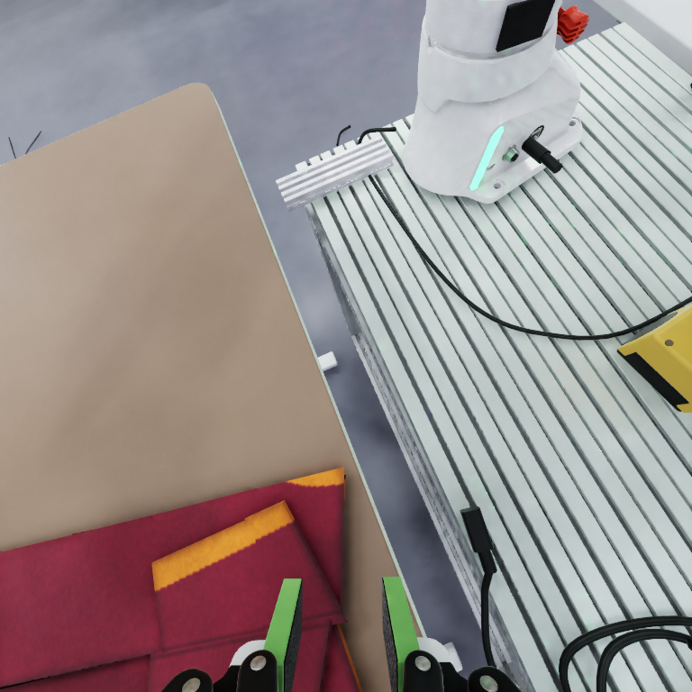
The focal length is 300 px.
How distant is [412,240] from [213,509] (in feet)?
1.17

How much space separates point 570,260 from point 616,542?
295 millimetres

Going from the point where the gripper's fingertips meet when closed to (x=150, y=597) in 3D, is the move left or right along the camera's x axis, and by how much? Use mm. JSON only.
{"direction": "left", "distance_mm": 126}

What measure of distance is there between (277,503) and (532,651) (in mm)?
270

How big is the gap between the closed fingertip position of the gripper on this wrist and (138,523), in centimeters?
16.5

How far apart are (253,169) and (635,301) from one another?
1.69 meters

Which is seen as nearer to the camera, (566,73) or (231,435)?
(231,435)

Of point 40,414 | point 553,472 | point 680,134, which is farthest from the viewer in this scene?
point 680,134

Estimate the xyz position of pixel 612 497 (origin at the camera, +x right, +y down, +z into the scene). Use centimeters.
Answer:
(25.4, 14.5, 28.9)

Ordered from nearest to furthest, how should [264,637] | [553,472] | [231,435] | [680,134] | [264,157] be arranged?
[264,637], [231,435], [553,472], [680,134], [264,157]

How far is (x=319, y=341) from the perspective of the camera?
4.013 ft

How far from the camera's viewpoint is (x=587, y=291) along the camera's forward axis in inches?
13.68

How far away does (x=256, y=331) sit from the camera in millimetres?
258

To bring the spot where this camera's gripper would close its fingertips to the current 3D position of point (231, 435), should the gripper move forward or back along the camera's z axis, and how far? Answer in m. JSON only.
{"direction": "forward", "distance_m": 0.093}

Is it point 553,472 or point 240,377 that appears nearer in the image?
point 240,377

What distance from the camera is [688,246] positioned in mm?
346

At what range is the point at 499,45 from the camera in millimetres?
249

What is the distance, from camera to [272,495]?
20.9 centimetres

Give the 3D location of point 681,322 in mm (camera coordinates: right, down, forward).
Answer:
(306, -22, 276)

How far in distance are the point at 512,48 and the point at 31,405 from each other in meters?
0.52

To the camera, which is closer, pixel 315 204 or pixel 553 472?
pixel 553 472

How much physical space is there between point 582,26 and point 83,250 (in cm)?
52.6

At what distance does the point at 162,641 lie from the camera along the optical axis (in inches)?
7.35

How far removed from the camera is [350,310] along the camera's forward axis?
0.91 metres

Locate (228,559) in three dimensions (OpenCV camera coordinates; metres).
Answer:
(-0.076, 0.138, 0.196)

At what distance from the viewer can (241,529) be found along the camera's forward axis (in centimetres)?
20.0

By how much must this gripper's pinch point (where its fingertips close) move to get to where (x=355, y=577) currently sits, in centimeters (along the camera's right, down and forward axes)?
(0.8, 3.1, 5.5)
